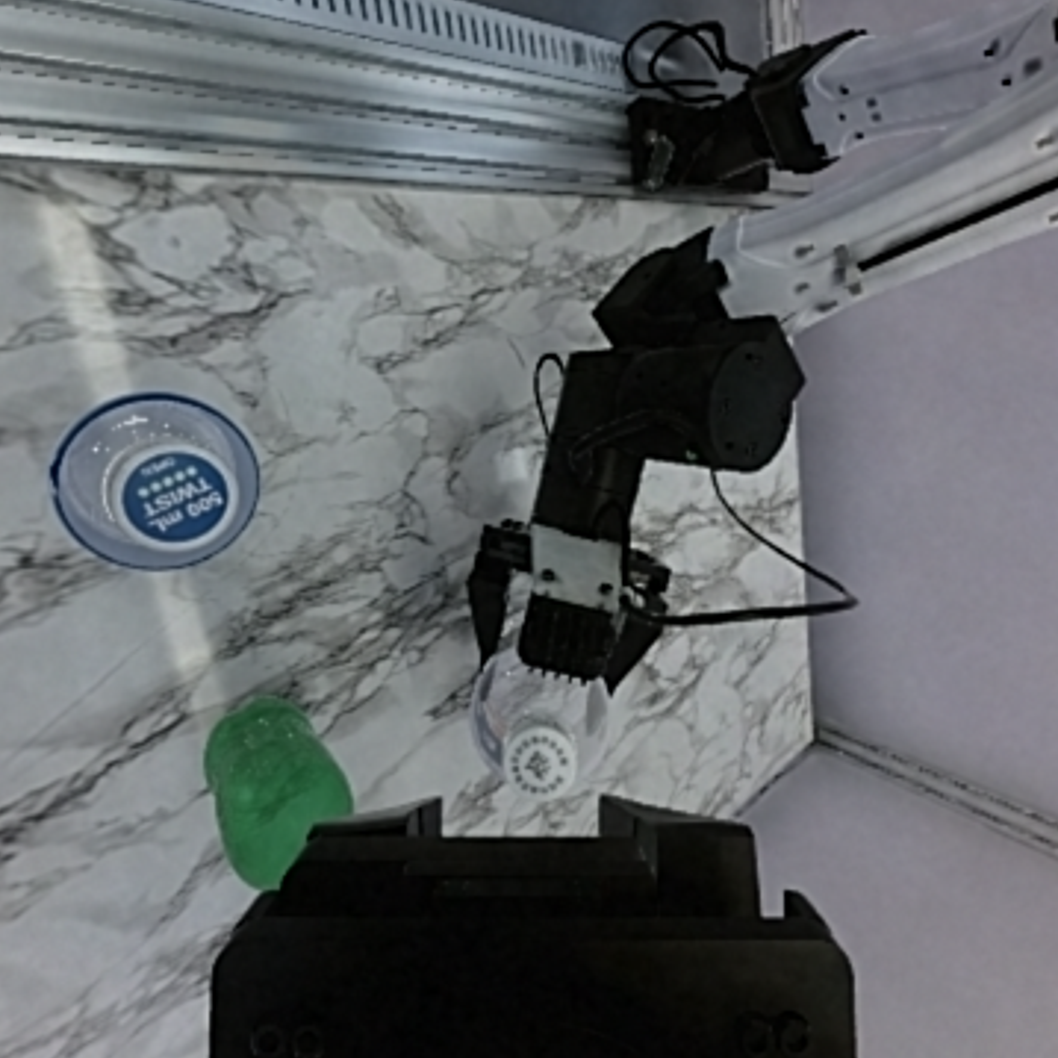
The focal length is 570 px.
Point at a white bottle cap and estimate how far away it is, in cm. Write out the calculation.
Position in the image: (526, 764)
Edges: (504, 758), (574, 758)
Apparent size = 574 − 504 = 70 px
Real size ≈ 2.8 cm
Depth = focal length × real size ÷ apparent size = 570 × 2.8 ÷ 70 = 22.8 cm
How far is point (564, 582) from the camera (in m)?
0.240
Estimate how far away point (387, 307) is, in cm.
39.7
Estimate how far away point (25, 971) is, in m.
0.308
